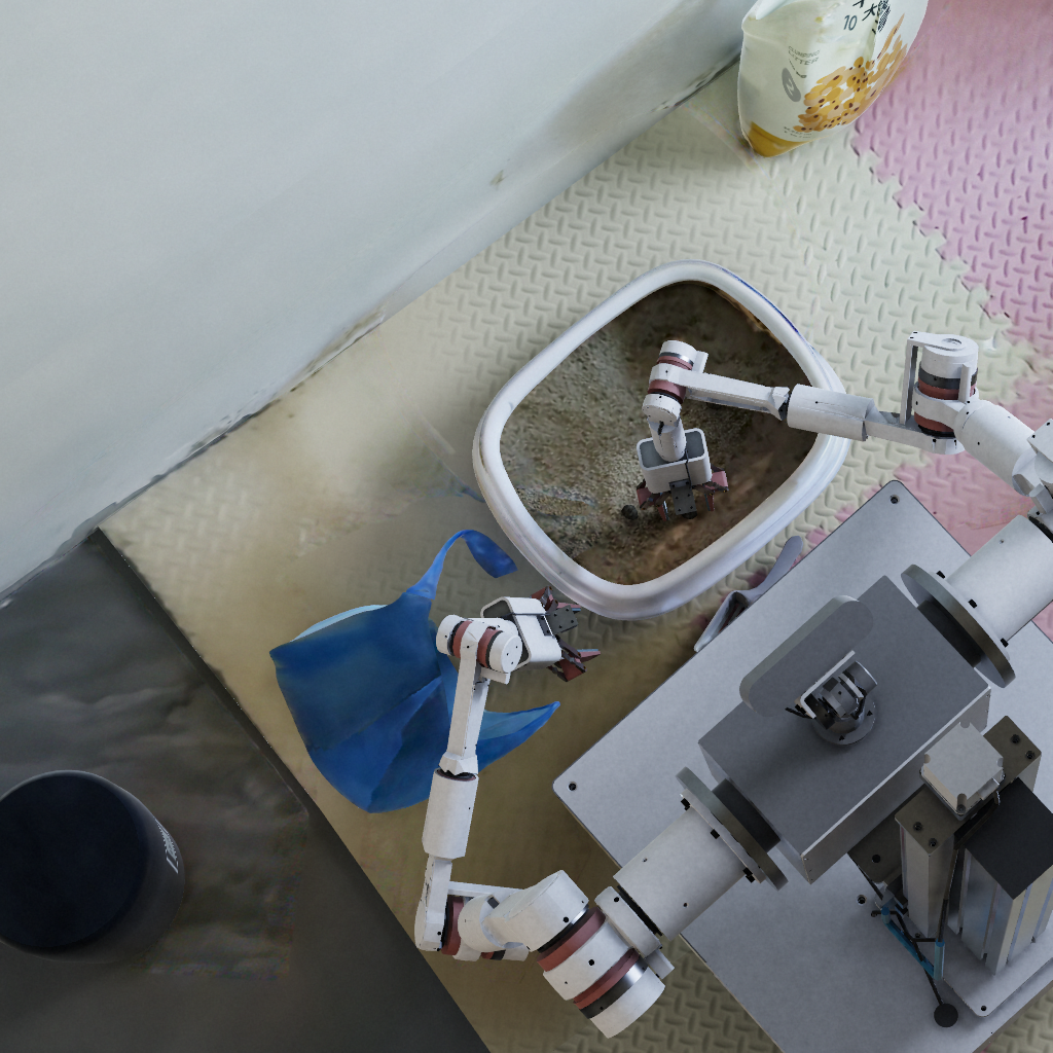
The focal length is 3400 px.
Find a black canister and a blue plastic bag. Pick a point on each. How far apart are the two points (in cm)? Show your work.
Black canister: pixel (63, 892), depth: about 417.4 cm
Blue plastic bag: pixel (391, 745), depth: about 437.6 cm
Offset in the image plane: about 42.9 cm
Depth offset = 437.6 - 417.4 = 20.2 cm
Straight-line distance = sqrt(offset in the image plane^2 + depth offset^2) = sqrt(42.9^2 + 20.2^2) = 47.4 cm
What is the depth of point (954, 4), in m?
4.594
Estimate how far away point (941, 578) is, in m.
3.655
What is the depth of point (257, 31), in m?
3.591
